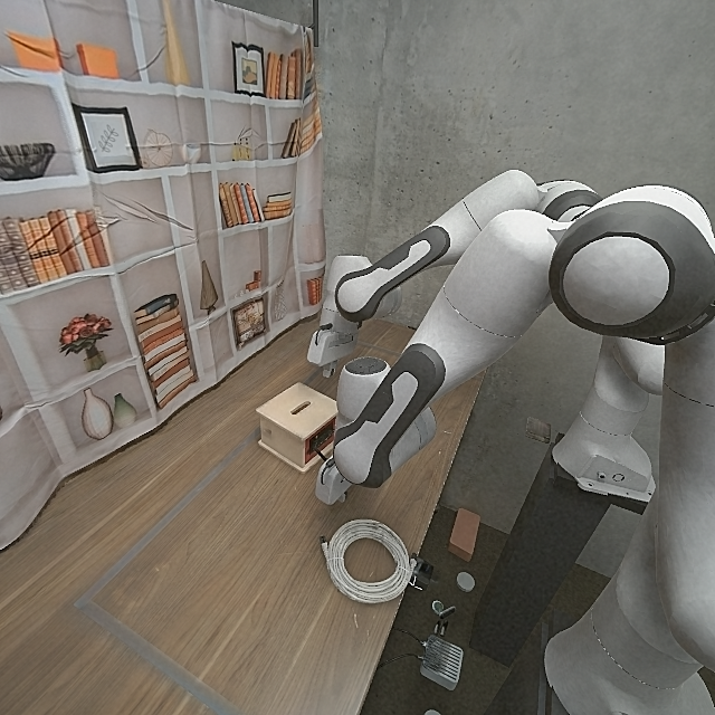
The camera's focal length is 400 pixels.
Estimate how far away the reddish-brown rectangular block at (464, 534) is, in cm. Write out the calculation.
Physical size ~ 21.0 cm
Opposite edges: (458, 556), (471, 511)
Size in the image = sqrt((471 - 458)**2 + (556 - 511)**2) = 47 px
Depth = focal length * physical size / size in the image = 400 * 21.0 / 47 = 178.7 cm
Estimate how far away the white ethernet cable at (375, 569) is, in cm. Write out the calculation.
Physical size ~ 15.9 cm
Opposite edges: (351, 520), (390, 599)
Size in the image = sqrt((390 - 351)**2 + (599 - 520)**2) = 88 px
Depth = focal length * physical size / size in the image = 400 * 15.9 / 88 = 72.3 cm
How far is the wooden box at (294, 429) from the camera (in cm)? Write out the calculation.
Physical size ~ 18.2 cm
Opposite edges: (277, 456), (319, 392)
Size in the image = sqrt((319 - 277)**2 + (456 - 392)**2) = 77 px
Depth = focal length * physical size / size in the image = 400 * 18.2 / 77 = 94.5 cm
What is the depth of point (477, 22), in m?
1.104
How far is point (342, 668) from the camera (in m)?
0.597
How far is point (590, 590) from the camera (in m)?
1.628
